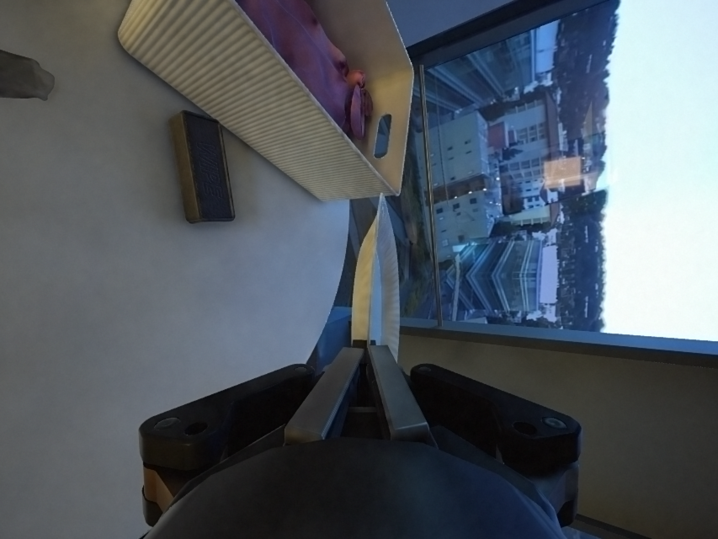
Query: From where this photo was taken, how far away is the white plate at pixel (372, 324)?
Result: Approx. 10.4 in
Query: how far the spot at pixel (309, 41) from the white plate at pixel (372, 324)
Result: Approx. 17.4 in
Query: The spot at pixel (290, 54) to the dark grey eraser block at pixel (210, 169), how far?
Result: Approx. 8.5 in
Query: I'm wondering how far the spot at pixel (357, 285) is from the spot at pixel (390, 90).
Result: Approx. 21.9 in
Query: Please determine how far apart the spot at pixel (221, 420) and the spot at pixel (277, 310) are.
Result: Approx. 16.1 in
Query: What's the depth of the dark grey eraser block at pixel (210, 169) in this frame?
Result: Approx. 14.2 in
